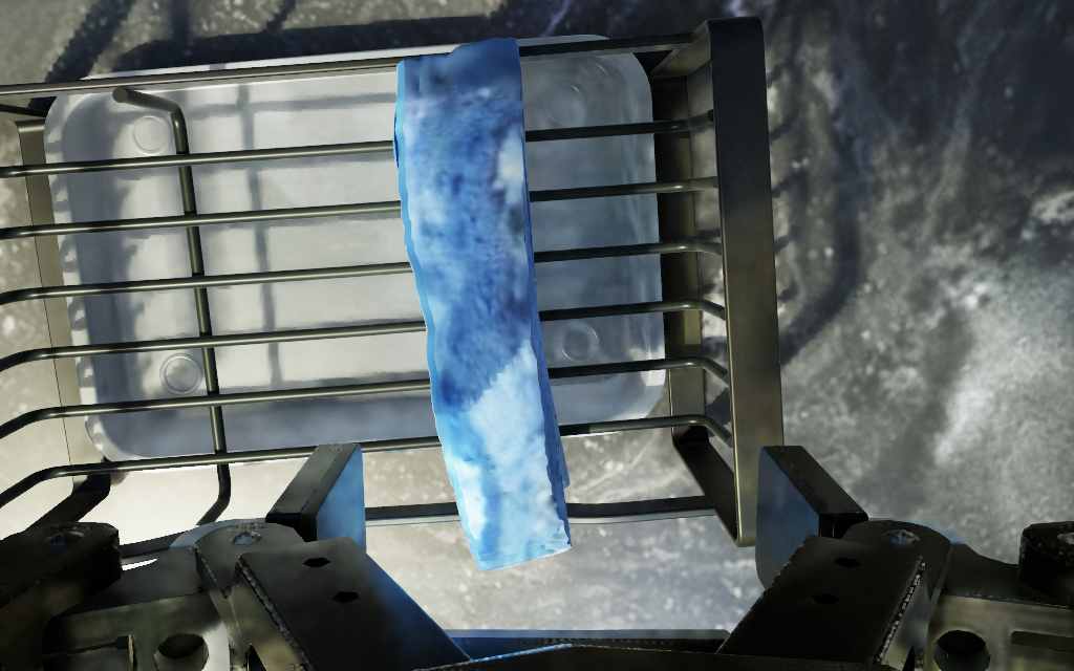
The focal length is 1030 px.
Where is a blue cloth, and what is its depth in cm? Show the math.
Location: (513, 415)
Opposite edges: (450, 52), (511, 567)
Apparent span = √((511 − 450)² + (567 − 52)²) = 519 px
Actual span ≈ 10.3 cm
Distance = focal length × actual span ÷ apparent span = 1030 × 10.3 ÷ 519 = 20.4 cm
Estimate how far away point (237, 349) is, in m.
0.293
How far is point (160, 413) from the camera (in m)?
0.295
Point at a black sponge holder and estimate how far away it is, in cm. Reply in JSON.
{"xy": [750, 197], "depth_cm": 20.5}
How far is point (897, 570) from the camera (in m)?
0.093
